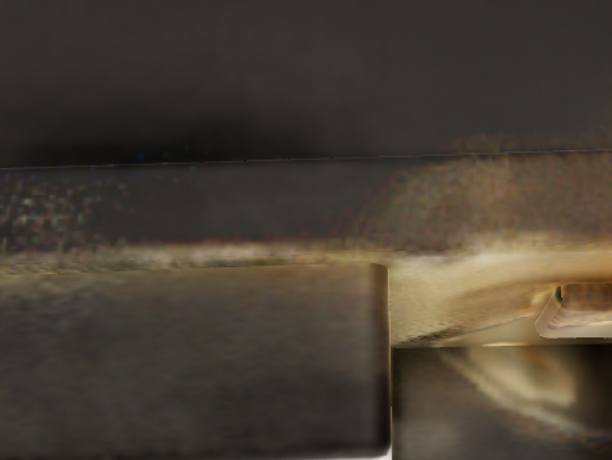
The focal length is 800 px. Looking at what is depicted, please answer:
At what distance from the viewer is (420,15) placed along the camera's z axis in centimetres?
6.1

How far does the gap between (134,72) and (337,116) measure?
15mm

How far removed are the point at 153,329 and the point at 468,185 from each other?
23 millimetres

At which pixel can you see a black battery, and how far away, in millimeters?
(274,226), 55 millimeters

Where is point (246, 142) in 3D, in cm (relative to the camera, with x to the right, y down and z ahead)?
(-0.4, -0.6, 5.8)

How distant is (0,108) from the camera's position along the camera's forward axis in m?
0.06

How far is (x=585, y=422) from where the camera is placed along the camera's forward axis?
0.07 meters

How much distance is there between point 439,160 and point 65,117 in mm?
26

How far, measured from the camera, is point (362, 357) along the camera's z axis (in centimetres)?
5.2

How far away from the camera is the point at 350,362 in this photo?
0.05 meters

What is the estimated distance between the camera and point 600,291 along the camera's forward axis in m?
0.06

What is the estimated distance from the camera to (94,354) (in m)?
0.05

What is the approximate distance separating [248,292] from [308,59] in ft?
0.06

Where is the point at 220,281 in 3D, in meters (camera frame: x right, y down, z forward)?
(-0.006, 0.004, 0.055)

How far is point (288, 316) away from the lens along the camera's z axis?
0.05 meters
